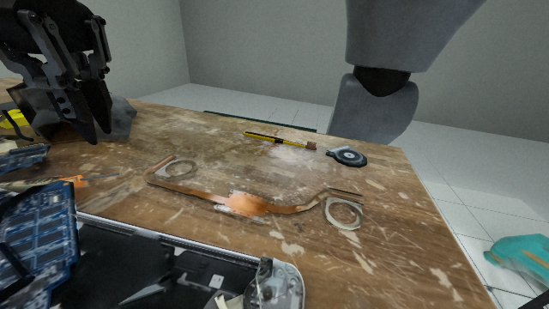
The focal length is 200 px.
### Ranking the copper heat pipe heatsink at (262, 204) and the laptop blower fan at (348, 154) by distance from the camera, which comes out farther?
Of the copper heat pipe heatsink at (262, 204) and the laptop blower fan at (348, 154), the one with the larger depth is the laptop blower fan.

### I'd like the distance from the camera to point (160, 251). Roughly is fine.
From the viewpoint of this photo, point (160, 251) is 0.16 meters away.

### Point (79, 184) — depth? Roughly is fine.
Relative to the camera, point (79, 184) sits at a depth of 0.22 meters.

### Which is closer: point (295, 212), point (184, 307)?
When point (295, 212) and point (184, 307) are compared by distance to the camera, the closer is point (184, 307).

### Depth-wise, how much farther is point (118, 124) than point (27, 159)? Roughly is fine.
Relative to point (27, 159), point (118, 124) is further back by 0.09 meters.

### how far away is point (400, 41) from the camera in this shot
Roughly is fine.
Judging by eye, point (400, 41) is 0.37 meters from the camera.

